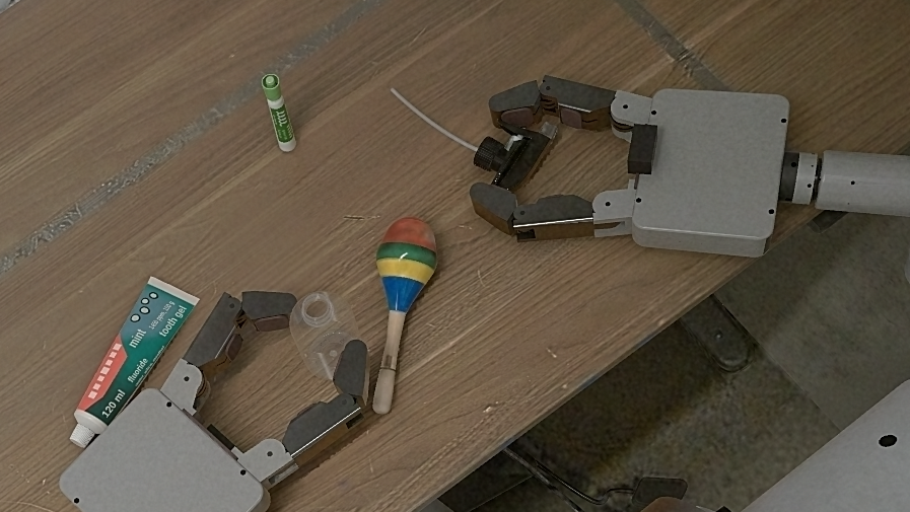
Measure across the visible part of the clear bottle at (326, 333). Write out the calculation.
Actual size: about 6.0 cm
Opposite edges: (297, 347), (355, 321)
Size in the image = sqrt((355 - 297)^2 + (347 - 321)^2) = 64 px
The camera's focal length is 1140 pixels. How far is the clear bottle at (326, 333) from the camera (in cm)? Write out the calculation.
Depth = focal length * actual size / size in the image = 1140 * 6.0 / 64 = 106.9 cm
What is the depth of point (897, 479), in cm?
52.0
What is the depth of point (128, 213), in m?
1.21
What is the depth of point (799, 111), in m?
1.16
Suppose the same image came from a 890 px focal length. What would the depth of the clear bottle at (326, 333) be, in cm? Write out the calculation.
Depth = focal length * actual size / size in the image = 890 * 6.0 / 64 = 83.4 cm
